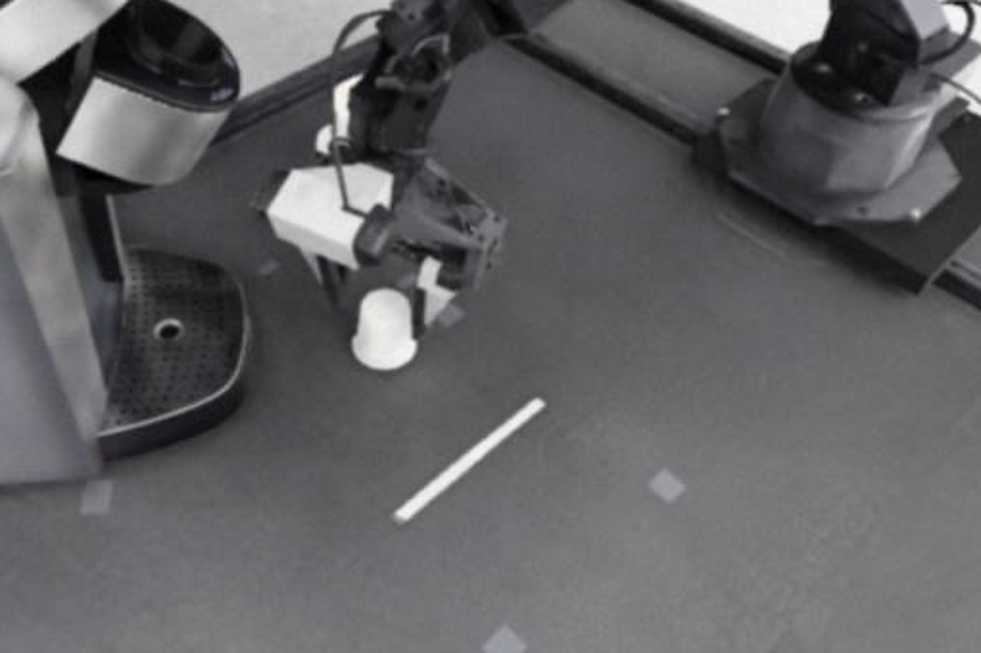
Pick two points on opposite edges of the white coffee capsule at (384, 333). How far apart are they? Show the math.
True size ~ 6.0 cm
Endpoints: (384, 290), (384, 368)
Size in the image = 368 - 290 = 78 px
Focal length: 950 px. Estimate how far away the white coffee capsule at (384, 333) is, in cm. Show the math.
Distance from the camera = focal length * true size / size in the image = 950 * 6.0 / 78 = 73.1 cm
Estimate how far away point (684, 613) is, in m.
0.604
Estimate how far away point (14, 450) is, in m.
0.617
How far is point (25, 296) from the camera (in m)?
0.505
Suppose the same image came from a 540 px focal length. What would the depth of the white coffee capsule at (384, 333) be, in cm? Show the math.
Distance from the camera = focal length * true size / size in the image = 540 * 6.0 / 78 = 41.5 cm
